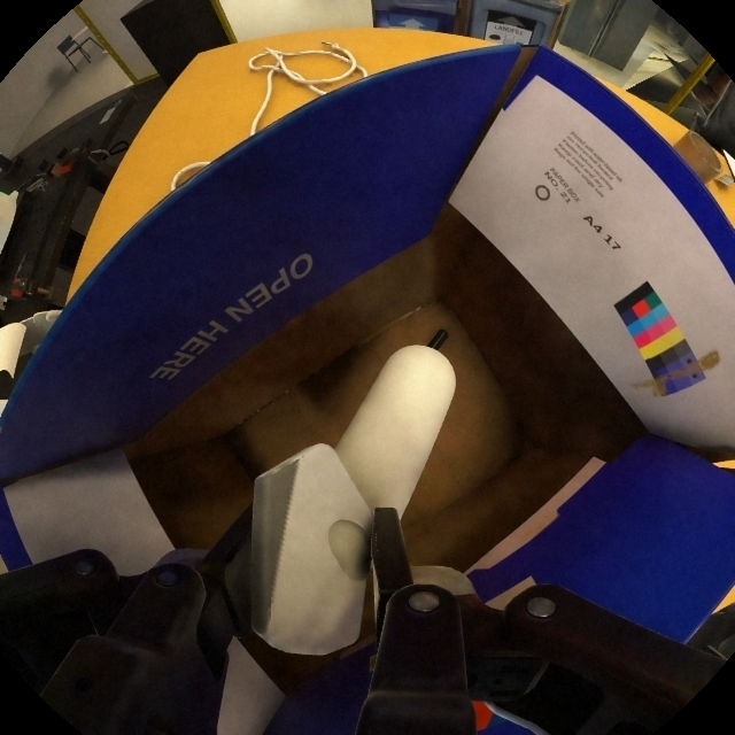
[INFO] range to the handheld controller at (306,572): 0.063 m
[INFO] the point at (419,524) observed depth: 0.251 m
[INFO] the handheld controller at (306,572) ↔ the point at (596,257) distance: 0.116 m
[INFO] the point at (596,257) or the point at (323,420) nearer camera: the point at (596,257)
[INFO] the point at (257,672)/the point at (311,403) closer to camera: the point at (257,672)
[INFO] distance from camera to the point at (585,219): 0.071 m
[INFO] Euclidean distance the point at (419,524) to the point at (598,586): 0.196 m
[INFO] measured depth of the point at (598,586): 0.068 m
